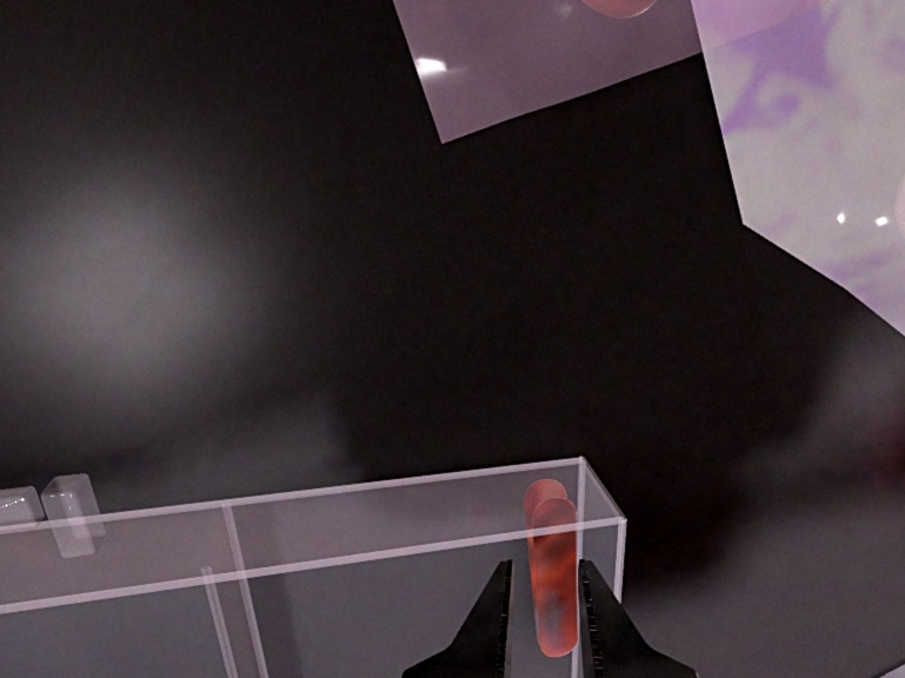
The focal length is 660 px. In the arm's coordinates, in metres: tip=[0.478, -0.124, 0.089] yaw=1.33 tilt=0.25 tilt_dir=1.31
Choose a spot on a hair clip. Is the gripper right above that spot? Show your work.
Hair clip: pixel (561, 549)
Where the gripper would land: (534, 538)
Offset right in the picture ≈ 0.006 m
Offset up in the picture ≈ -0.003 m
Picture right, in the arm's axes = (cos(yaw), sin(yaw)) = (cos(1.33), sin(1.33)) = (0.238, 0.971)
Picture up, in the arm's axes = (-sin(yaw), cos(yaw)) = (-0.971, 0.238)
Move = offset right · picture right + offset up · picture up = 0.006 · (0.238, 0.971) + (-0.003) · (-0.971, 0.238) = (0.004, 0.005) m
New position = tip + move = (0.478, -0.124) + (0.004, 0.005) = (0.482, -0.119) m
Length of the move = √(0.004² + 0.005²) = 0.006 m
Lined up (within 0.02 m)? 0.006 < 0.02, so yes
